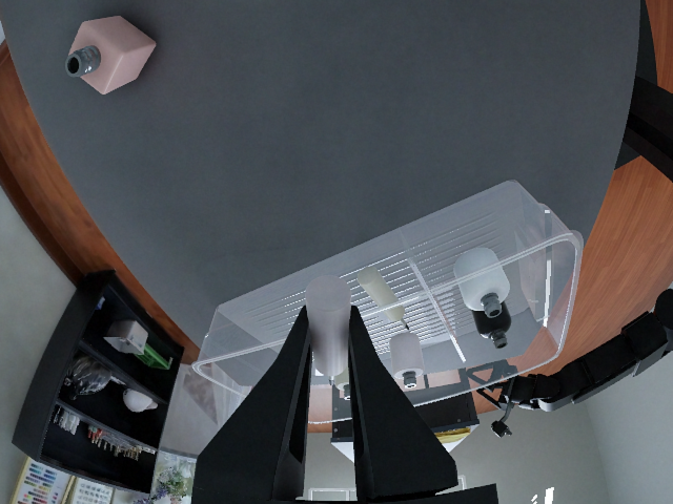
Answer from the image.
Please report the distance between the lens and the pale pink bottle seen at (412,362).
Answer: around 251 mm
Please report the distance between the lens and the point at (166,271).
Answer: around 221 mm
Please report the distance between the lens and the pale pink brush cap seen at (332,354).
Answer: around 117 mm
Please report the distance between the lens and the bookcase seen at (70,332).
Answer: around 1011 mm
